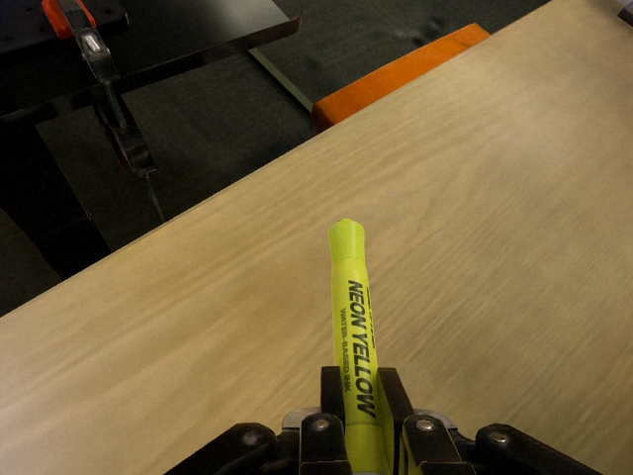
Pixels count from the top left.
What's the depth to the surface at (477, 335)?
0.293 m
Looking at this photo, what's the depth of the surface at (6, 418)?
0.231 m
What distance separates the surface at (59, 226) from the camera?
0.541 m
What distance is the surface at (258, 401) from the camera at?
0.253 m
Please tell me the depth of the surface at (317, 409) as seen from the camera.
0.141 m
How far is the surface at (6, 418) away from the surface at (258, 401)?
0.130 m
